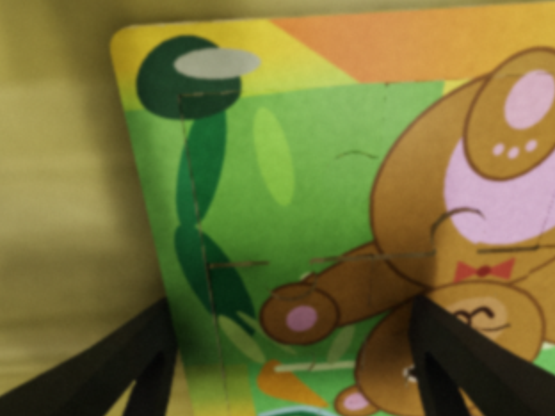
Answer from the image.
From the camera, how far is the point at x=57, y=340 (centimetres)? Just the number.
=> 12.1
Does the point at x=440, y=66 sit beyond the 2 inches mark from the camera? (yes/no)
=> Yes
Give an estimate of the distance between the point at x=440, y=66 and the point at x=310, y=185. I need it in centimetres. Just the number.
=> 3.5
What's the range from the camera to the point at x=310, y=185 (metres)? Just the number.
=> 0.093
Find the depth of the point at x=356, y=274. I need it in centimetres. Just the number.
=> 10.6
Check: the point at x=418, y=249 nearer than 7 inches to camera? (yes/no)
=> Yes
